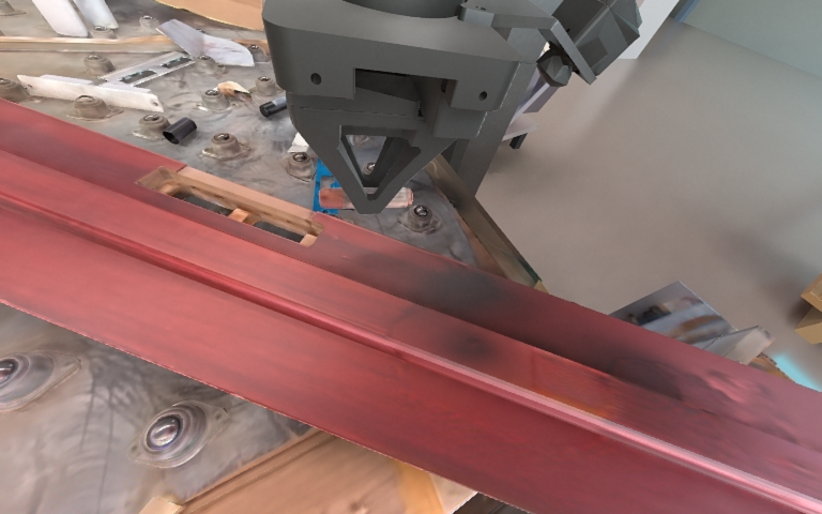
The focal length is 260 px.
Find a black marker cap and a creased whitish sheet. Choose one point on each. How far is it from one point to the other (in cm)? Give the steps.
Black marker cap: pixel (170, 134), depth ≈ 28.0 cm
Creased whitish sheet: pixel (222, 50), depth ≈ 39.4 cm
Offset across the image ≈ 18.3 cm
Depth offset = 39.4 - 28.0 = 11.4 cm
Total distance = √(offset across the image² + depth offset²) = √(18.3² + 11.4²) = 21.6 cm
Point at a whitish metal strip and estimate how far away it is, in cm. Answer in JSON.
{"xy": [145, 95], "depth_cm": 29.5}
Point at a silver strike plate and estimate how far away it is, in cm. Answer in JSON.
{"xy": [116, 77], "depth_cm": 32.4}
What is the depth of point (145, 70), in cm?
34.5
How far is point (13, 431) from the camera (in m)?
0.14
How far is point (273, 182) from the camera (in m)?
0.27
